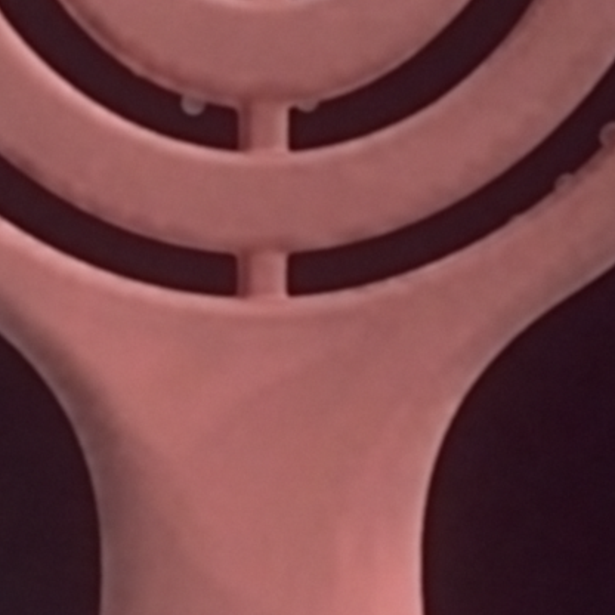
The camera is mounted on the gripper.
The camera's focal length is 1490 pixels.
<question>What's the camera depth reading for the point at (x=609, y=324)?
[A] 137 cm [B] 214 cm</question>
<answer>A</answer>
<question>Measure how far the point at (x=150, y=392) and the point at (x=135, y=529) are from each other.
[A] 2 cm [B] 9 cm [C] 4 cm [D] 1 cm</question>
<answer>D</answer>
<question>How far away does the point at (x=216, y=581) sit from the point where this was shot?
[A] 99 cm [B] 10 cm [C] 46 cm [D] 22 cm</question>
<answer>B</answer>
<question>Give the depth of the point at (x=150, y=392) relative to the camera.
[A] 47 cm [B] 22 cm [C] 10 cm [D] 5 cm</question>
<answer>C</answer>
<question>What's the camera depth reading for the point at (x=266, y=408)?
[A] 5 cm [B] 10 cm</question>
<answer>B</answer>
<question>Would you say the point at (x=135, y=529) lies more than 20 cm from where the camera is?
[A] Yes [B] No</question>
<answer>B</answer>
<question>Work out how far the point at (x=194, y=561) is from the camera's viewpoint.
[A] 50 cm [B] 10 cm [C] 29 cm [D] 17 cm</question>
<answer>B</answer>
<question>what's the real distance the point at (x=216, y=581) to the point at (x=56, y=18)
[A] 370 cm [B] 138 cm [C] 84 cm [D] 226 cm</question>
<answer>B</answer>
